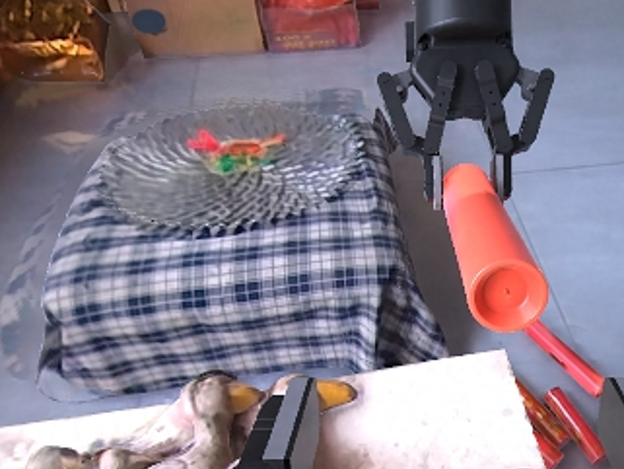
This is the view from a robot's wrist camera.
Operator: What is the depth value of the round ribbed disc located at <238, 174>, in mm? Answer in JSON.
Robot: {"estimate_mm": 1133}
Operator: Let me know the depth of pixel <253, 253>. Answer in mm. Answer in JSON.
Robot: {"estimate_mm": 947}
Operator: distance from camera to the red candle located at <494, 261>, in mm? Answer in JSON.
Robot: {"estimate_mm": 252}
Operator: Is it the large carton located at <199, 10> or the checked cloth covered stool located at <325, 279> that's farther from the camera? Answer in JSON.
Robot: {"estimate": "large carton"}
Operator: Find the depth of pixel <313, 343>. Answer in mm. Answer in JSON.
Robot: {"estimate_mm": 990}
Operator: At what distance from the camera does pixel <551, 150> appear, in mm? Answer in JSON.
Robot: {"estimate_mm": 1464}
